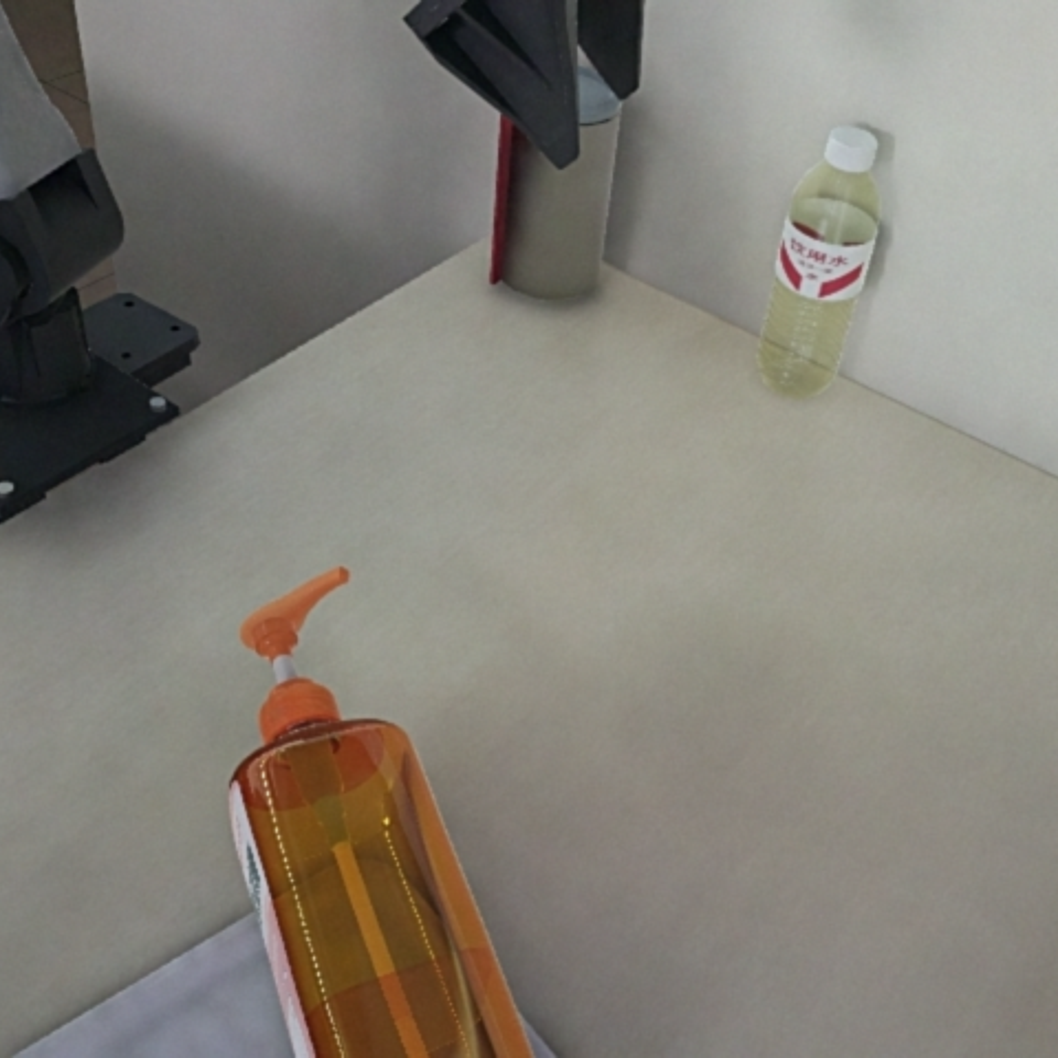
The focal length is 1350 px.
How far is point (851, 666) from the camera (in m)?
0.78
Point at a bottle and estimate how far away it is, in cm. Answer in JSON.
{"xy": [836, 256], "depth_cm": 87.8}
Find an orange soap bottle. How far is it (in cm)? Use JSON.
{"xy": [344, 931], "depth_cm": 50.0}
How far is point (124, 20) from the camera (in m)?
1.21
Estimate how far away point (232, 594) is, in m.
0.74
